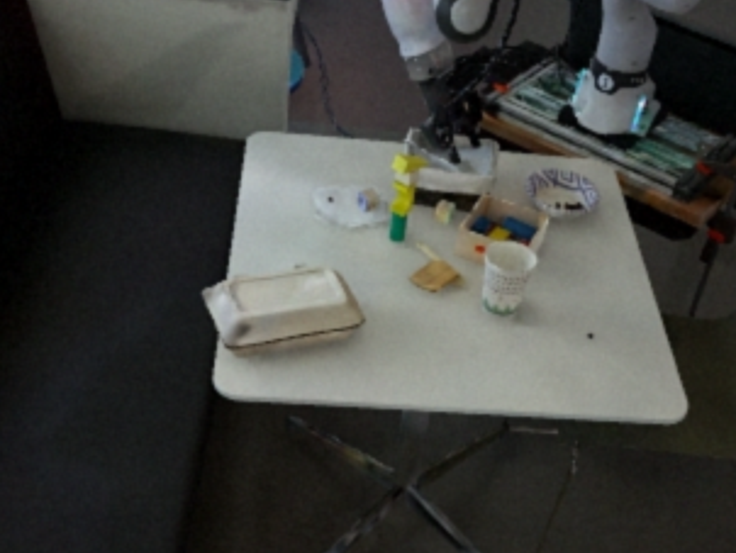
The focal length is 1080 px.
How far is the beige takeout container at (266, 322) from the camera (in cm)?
173.4
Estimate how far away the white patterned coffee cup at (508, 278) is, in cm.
183.7
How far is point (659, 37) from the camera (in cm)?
239.8
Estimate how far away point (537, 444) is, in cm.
265.4
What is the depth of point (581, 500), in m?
2.540
